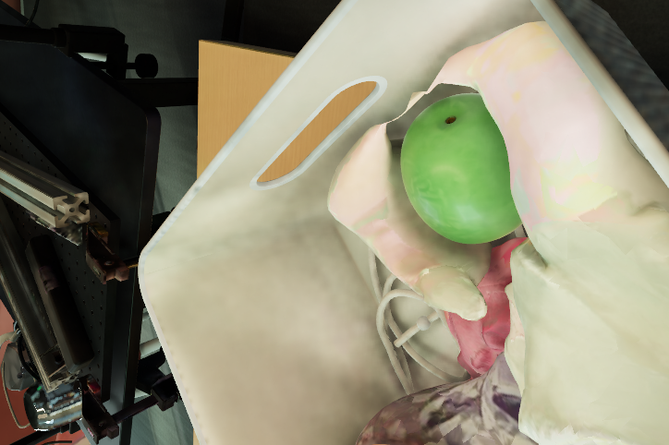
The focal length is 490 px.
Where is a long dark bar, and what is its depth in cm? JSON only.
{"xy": [41, 263], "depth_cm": 70.5}
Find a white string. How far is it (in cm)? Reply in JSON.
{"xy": [424, 321], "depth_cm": 34.9}
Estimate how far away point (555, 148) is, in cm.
18.5
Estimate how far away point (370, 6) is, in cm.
18.0
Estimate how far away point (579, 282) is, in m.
0.191
